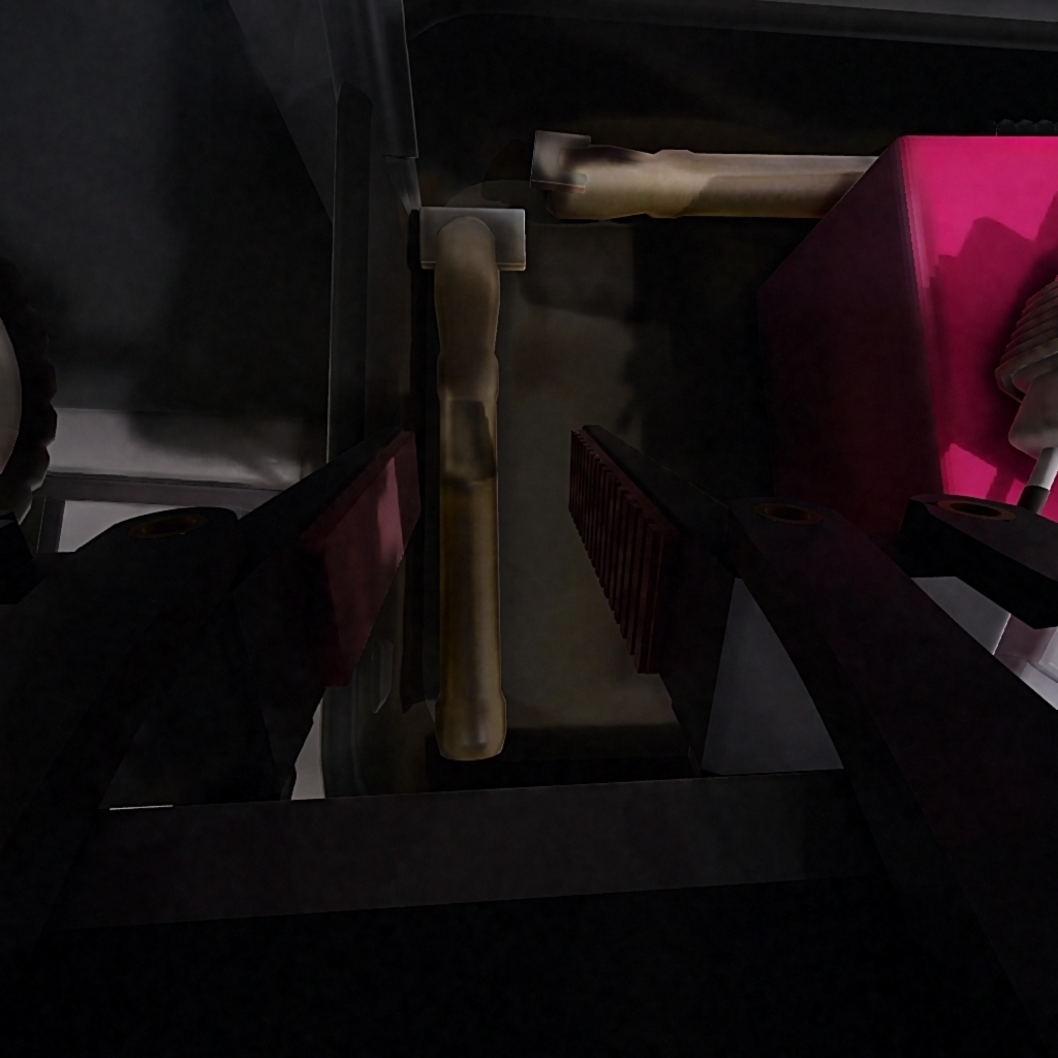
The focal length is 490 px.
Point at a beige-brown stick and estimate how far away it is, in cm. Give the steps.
Location: (470, 429)
Opposite edges: (472, 207), (472, 760)
Span in the image = 760 - 207 = 553 px
True span ~ 18.1 cm
Distance from the camera = focal length * true span / span in the image = 490 * 18.1 / 553 = 16.0 cm
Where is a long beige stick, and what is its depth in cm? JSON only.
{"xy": [717, 192], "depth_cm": 17.7}
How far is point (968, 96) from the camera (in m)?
0.17
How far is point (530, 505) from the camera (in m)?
0.19
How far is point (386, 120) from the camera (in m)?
0.15
